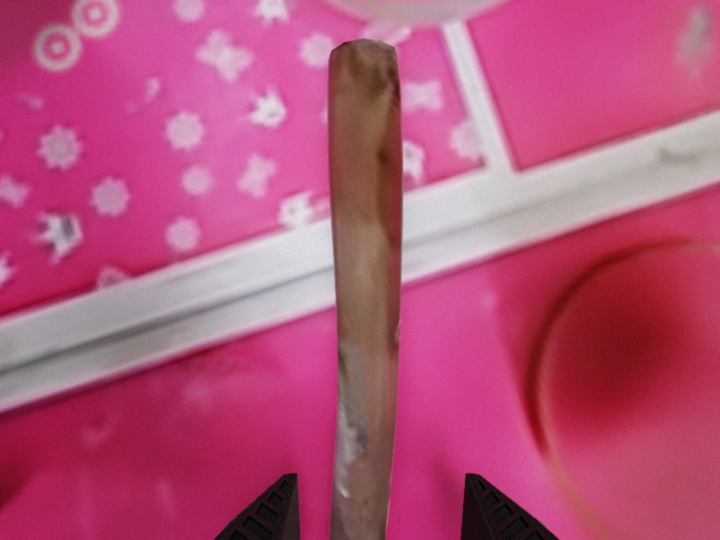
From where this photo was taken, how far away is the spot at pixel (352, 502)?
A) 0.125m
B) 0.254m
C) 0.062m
A)
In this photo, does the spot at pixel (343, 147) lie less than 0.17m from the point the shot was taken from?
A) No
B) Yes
B)
